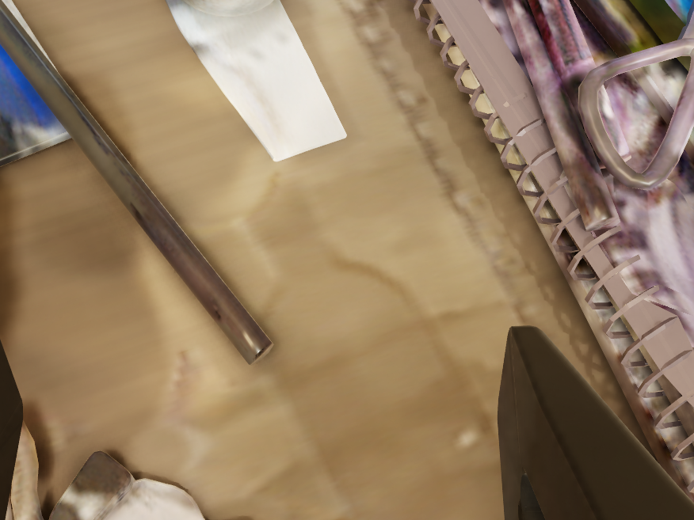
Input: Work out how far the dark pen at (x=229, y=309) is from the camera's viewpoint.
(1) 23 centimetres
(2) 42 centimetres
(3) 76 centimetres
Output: 1
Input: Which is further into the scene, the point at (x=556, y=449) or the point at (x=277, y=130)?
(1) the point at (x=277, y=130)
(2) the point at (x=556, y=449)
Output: 1
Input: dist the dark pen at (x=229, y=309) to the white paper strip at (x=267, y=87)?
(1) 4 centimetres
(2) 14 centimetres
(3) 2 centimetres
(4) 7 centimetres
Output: 4
